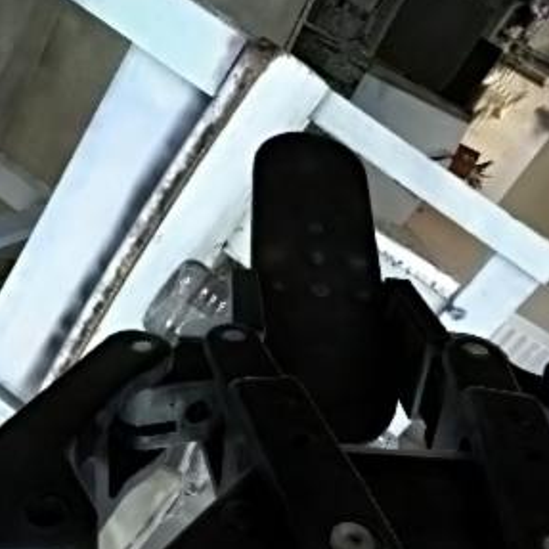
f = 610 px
Operator: Now determine: the spot at pixel (385, 150) or the white chair near (150, 203), which is farther from the camera?
Robot: Looks like the spot at pixel (385, 150).
Operator: Which is more close to camera, the spot at pixel (507, 373) or the spot at pixel (349, 224)?
Robot: The spot at pixel (507, 373), it seems.
Operator: Less than 0.09 m from the camera: is that where the spot at pixel (299, 285) is? (yes/no)
Robot: no
Operator: How far off is the spot at pixel (272, 213) from whoever took this picture?
Robot: Depth: 0.184 m.
Operator: Tell me the distance from the viewpoint to the spot at pixel (142, 127).
Robot: Somewhere near 0.283 m.
Operator: the depth at the spot at pixel (131, 69)?
Robot: Depth: 0.278 m.
